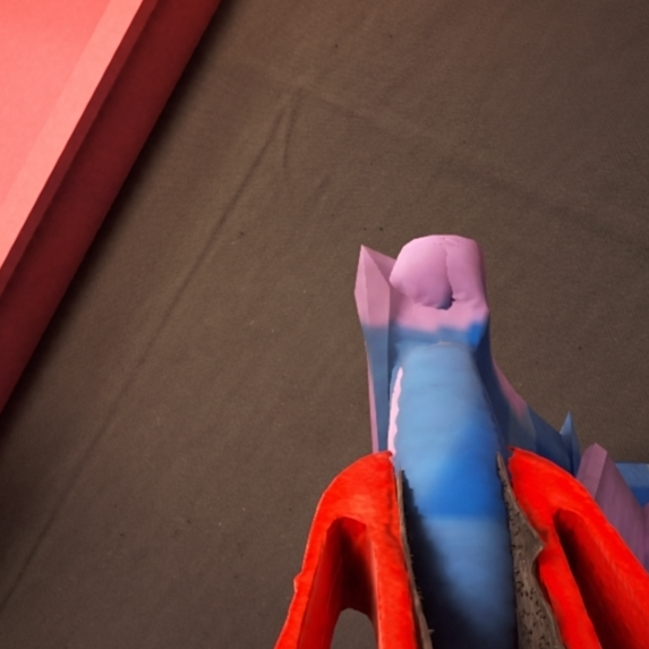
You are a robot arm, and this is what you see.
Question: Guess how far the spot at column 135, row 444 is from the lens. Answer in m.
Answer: about 0.412 m

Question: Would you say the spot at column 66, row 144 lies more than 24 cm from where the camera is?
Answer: yes

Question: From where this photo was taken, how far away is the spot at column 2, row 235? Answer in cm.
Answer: about 41.5 cm

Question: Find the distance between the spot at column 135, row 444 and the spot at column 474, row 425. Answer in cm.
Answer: about 34.4 cm

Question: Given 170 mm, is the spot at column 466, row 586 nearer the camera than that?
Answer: yes

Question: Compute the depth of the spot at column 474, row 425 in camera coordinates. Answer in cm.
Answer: about 8.9 cm

